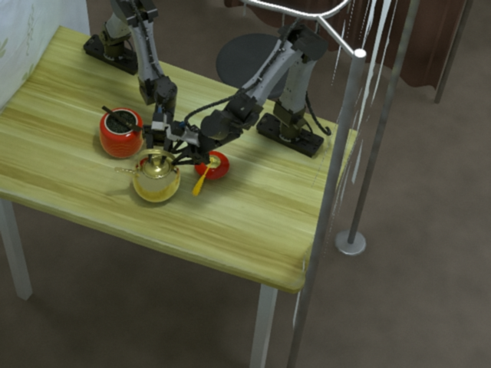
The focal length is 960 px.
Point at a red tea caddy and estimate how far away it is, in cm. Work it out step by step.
Location: (117, 141)
Opposite edges: (99, 129), (140, 149)
Span in pixels = sqrt((140 - 99)^2 + (149 - 129)^2) = 46 px
Real span: about 13.4 cm
Distance = focal length * real span / span in pixels = 960 * 13.4 / 46 = 279.7 cm
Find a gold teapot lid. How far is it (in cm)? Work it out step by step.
Location: (154, 166)
Opposite edges: (142, 167), (171, 167)
Span in pixels = 171 - 142 = 29 px
Real span: about 8.0 cm
Distance = focal length * real span / span in pixels = 960 * 8.0 / 29 = 264.8 cm
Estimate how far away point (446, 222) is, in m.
3.633
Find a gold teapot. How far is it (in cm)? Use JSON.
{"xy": [157, 192], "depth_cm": 264.2}
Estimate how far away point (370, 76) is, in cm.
258.0
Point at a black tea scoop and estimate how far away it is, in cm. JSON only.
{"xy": [136, 128], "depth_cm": 272.7}
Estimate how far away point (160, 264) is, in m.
3.449
